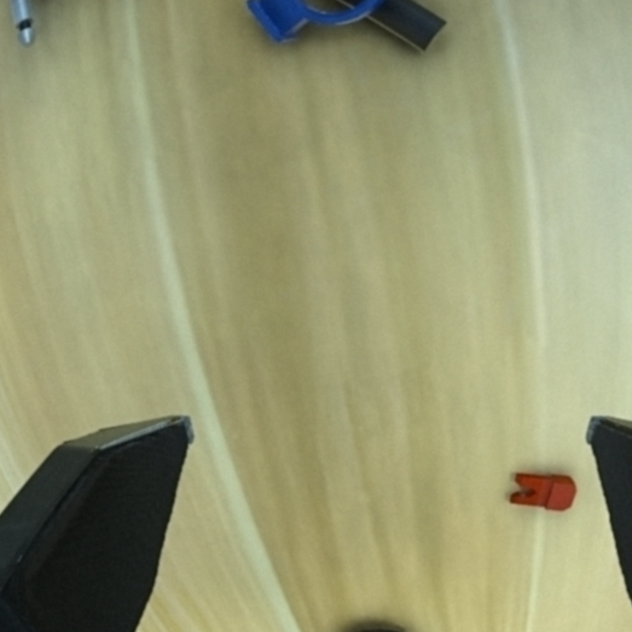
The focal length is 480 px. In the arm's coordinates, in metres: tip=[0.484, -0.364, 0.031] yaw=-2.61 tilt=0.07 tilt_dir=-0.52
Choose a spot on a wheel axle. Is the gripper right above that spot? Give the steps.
Wheel axle: pixel (21, 21)
Spot straight below the gripper: (395, 290)
Error right in the image ≈ -0.140 m
Error up in the image ≈ 0.118 m
Image right, in the arm's axes = (cos(yaw), sin(yaw)) = (cos(-2.61), sin(-2.61)) = (-0.862, -0.507)
Image up, in the arm's axes = (-sin(yaw), cos(yaw)) = (0.507, -0.862)
Move = error right · image right + error up · image up = -0.140 · (-0.862, -0.507) + 0.118 · (0.507, -0.862) = (0.181, -0.031) m
Goal = tip + move = (0.484, -0.364) + (0.181, -0.031) = (0.665, -0.395) m
Length of the move = √(0.181² + (-0.031)²) = 0.184 m
Lined up (within 0.02 m)? 0.184 ≥ 0.02, so no
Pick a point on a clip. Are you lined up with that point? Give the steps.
Clip: pixel (562, 488)
Spot straight below the gripper: (395, 290)
Error right in the image ≈ 0.077 m
Error up in the image ≈ -0.086 m
Image right, in the arm's axes = (cos(yaw), sin(yaw)) = (cos(-2.61), sin(-2.61)) = (-0.862, -0.507)
Image up, in the arm's axes = (-sin(yaw), cos(yaw)) = (0.507, -0.862)
Move = error right · image right + error up · image up = 0.077 · (-0.862, -0.507) + (-0.086) · (0.507, -0.862) = (-0.110, 0.035) m
Goal = tip + move = (0.484, -0.364) + (-0.110, 0.035) = (0.374, -0.329) m
Length of the move = √((-0.110)² + 0.035²) = 0.115 m
Lined up (within 0.02 m)? 0.115 ≥ 0.02, so no
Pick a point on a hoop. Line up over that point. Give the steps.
Hoop: pixel (288, 3)
Spot straight below the gripper: (395, 290)
Error right in the image ≈ -0.035 m
Error up in the image ≈ 0.104 m
Image right, in the arm's axes = (cos(yaw), sin(yaw)) = (cos(-2.61), sin(-2.61)) = (-0.862, -0.507)
Image up, in the arm's axes = (-sin(yaw), cos(yaw)) = (0.507, -0.862)
Move = error right · image right + error up · image up = -0.035 · (-0.862, -0.507) + 0.104 · (0.507, -0.862) = (0.083, -0.072) m
Goal = tip + move = (0.484, -0.364) + (0.083, -0.072) = (0.567, -0.436) m
Length of the move = √(0.083² + (-0.072)²) = 0.110 m
Already lined up (within 0.02 m)? 0.110 ≥ 0.02, so no
